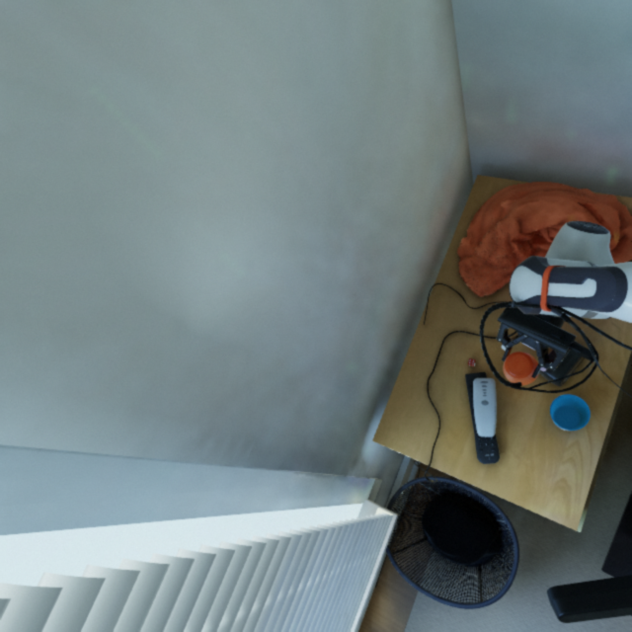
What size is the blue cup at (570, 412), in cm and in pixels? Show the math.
Physical size: about 8.2 cm
Edge pixels: (550, 412), (590, 412)
Apparent size = 590 - 550 = 40 px
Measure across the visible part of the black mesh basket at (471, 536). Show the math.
Physical size: about 33.2 cm
Edge pixels: (424, 595), (477, 489)
Apparent size = sqrt((477 - 424)^2 + (595 - 489)^2) = 119 px
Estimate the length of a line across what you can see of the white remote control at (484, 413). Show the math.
Physical size: about 13.3 cm
Edge pixels: (484, 378), (484, 436)
Apparent size = 436 - 378 = 58 px
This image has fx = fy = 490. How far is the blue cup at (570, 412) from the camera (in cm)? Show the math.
Depth = focal length * physical size / apparent size = 490 * 8.2 / 40 = 100.4 cm
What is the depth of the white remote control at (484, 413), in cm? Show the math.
Depth = focal length * physical size / apparent size = 490 * 13.3 / 58 = 112.4 cm
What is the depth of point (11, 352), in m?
0.390
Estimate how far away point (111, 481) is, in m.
0.521
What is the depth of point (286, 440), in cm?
88.7
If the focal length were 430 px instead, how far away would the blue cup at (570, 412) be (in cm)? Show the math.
Depth = focal length * physical size / apparent size = 430 * 8.2 / 40 = 88.1 cm
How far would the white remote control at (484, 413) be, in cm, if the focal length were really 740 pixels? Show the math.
Depth = focal length * physical size / apparent size = 740 * 13.3 / 58 = 169.7 cm
